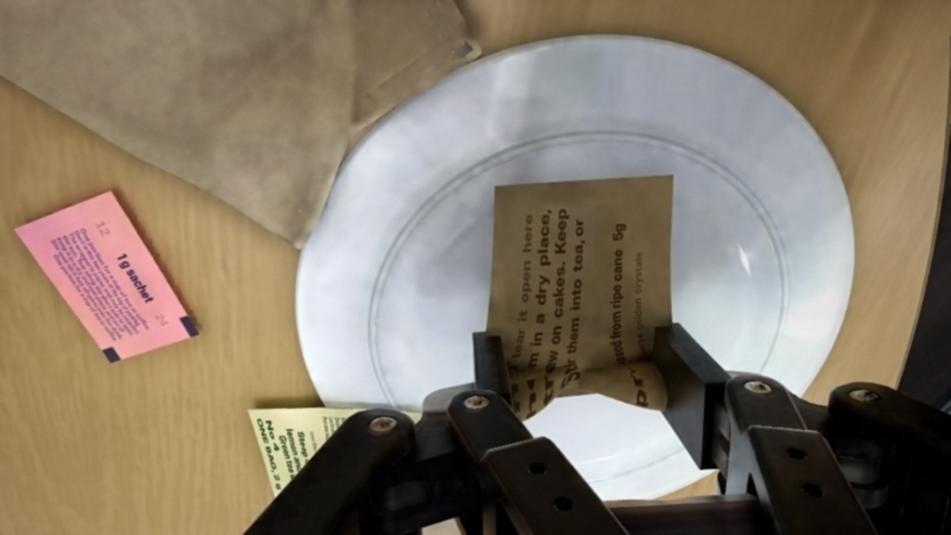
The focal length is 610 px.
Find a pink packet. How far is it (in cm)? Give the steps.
Location: (84, 272)
Opposite edges: (62, 209), (149, 350)
Span in pixels = sqrt((149 - 62)^2 + (350 - 209)^2) = 166 px
Physical span: about 5.3 cm
Depth = focal length * physical span / span in pixels = 610 * 5.3 / 166 = 19.5 cm
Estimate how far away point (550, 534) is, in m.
0.080
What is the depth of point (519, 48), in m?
0.167
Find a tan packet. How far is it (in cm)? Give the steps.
Location: (563, 236)
Opposite edges: (489, 297), (671, 298)
Span in pixels = sqrt((671 - 489)^2 + (298 - 297)^2) = 182 px
Physical span: about 4.8 cm
Depth = focal length * physical span / span in pixels = 610 * 4.8 / 182 = 16.1 cm
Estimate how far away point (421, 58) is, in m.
0.156
